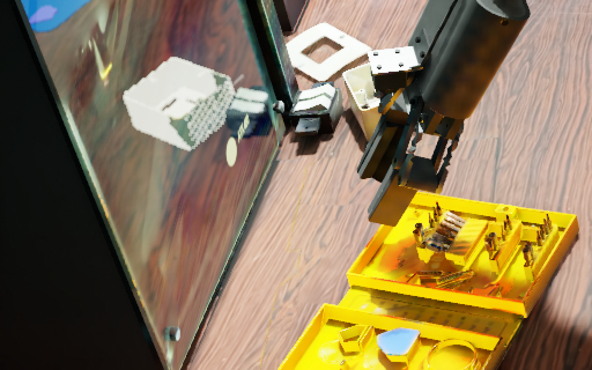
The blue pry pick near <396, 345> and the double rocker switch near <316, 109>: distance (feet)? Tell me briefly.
Straight line: 1.0 ft.
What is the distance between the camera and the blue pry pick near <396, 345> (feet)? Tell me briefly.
Close to 4.4 ft.
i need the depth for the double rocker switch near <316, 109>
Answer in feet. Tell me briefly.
About 5.2 ft.
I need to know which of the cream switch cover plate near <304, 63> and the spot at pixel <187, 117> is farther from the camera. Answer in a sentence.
That's the cream switch cover plate near <304, 63>.
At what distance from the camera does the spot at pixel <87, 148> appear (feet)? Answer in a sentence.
I'd say 4.1 ft.
